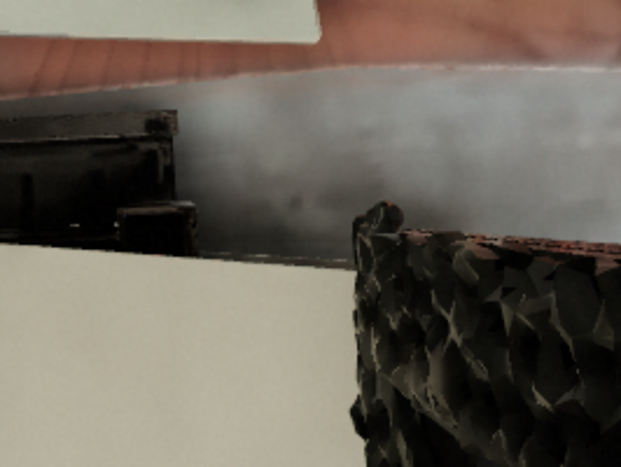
<question>Range to the point at <239, 71>? Measure in mm.</question>
<answer>Measured from the camera, the point at <239, 71> is 193 mm away.</answer>
<question>Please tell me the depth of the point at <447, 276> as seen from the camera. Measure in mm.</question>
<answer>From the look of it, the point at <447, 276> is 71 mm from the camera.</answer>
<question>Is the point at <323, 335> nearer to the camera than the point at <314, 80>, or the other way round?</question>
<answer>From the camera's viewpoint, the closer of the point at <314, 80> and the point at <323, 335> is the point at <323, 335>.</answer>
<question>What's the depth of the point at <335, 323> in this frame? Measure in mm.</question>
<answer>Along the camera's viewing axis, the point at <335, 323> is 159 mm out.</answer>
<question>Ranking the point at <26, 262> and the point at <243, 108> by distance from the camera, which comes out farther?</question>
<answer>As for the point at <26, 262> and the point at <243, 108>, the farther away is the point at <243, 108>.</answer>
<question>What distance is there between the point at <243, 108> and the point at <26, 262>? Measure in mm.</question>
<answer>From the point at <243, 108> to the point at <26, 262> it is 58 mm.</answer>
